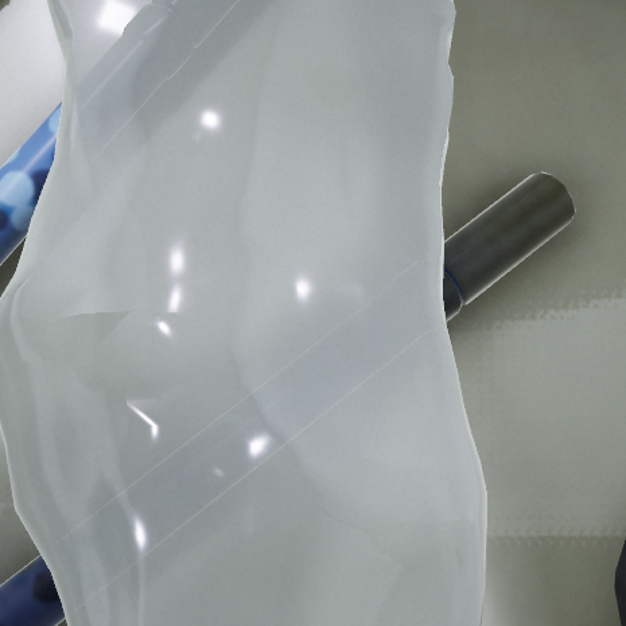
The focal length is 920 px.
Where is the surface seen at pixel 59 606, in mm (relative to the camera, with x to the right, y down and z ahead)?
(-30, 34, 107)

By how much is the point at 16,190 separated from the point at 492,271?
0.204 feet

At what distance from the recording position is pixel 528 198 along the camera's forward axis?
0.413 feet

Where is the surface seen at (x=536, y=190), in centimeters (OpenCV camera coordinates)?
(3.0, -1.7, 12.6)

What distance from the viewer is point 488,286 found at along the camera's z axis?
126mm

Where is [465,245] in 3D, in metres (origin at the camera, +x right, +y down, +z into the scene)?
(0.020, -0.009, 0.123)

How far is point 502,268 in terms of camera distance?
125mm

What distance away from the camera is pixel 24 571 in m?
0.108

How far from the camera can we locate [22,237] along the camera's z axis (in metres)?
0.119

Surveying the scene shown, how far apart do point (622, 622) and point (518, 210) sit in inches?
2.22

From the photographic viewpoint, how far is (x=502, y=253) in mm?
124

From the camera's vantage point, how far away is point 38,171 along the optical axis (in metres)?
0.118

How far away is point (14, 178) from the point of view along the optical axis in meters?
0.117

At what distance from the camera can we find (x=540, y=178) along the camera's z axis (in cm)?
12.8
